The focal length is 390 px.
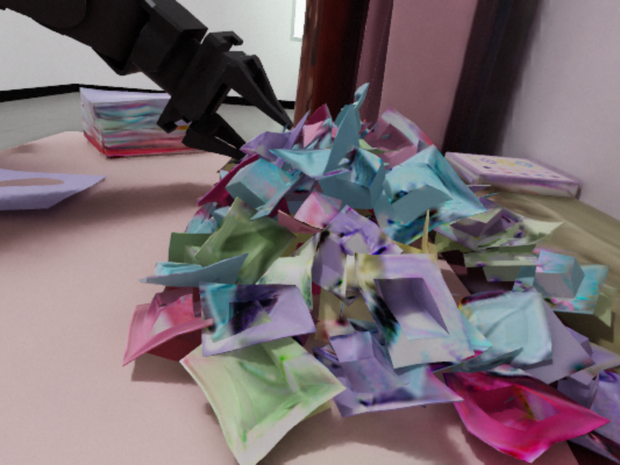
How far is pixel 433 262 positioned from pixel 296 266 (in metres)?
0.071

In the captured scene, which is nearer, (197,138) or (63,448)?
(63,448)

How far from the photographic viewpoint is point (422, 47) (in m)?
0.682

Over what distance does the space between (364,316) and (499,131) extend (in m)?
0.725

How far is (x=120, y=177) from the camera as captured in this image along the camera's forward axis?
1.500ft

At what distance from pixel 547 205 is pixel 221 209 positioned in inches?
17.91

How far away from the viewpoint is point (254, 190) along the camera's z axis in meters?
0.232

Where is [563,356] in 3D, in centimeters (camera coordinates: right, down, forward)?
(11.9, 5.8, 18.8)

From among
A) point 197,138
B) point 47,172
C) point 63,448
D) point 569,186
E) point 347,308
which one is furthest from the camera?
point 569,186

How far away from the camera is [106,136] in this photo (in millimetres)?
511

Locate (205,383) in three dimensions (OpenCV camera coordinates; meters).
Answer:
(-0.043, 0.062, 0.157)

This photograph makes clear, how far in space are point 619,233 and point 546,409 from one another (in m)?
0.368

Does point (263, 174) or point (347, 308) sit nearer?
point (347, 308)

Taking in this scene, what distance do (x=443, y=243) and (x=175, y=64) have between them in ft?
0.931

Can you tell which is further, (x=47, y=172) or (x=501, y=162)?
(x=501, y=162)

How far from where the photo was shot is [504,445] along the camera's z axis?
0.501 ft

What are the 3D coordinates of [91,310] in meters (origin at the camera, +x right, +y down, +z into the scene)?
(-0.129, 0.046, 0.224)

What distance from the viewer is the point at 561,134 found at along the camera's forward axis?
0.605 meters

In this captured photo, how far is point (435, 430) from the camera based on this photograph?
0.568 ft

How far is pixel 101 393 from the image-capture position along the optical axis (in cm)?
17.1

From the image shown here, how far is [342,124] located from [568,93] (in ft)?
1.791

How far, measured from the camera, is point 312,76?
932 mm

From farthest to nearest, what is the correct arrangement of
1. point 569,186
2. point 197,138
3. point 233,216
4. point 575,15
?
point 575,15 → point 569,186 → point 197,138 → point 233,216
